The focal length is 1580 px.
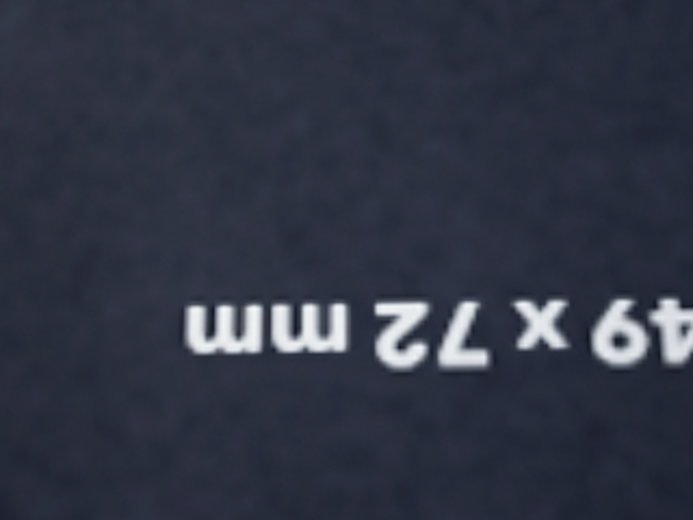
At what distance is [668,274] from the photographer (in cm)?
8.5

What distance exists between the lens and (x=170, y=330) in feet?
0.279

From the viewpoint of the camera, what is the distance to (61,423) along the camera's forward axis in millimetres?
84

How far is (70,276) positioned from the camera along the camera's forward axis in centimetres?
8.6

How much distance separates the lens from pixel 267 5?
0.091 meters

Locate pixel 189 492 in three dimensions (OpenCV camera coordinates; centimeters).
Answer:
(-0.8, 1.2, 8.2)

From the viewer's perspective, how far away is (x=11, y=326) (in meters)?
0.085

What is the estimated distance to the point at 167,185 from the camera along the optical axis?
0.088 m

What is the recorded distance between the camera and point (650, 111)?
8.8 centimetres

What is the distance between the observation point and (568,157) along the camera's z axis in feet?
0.287
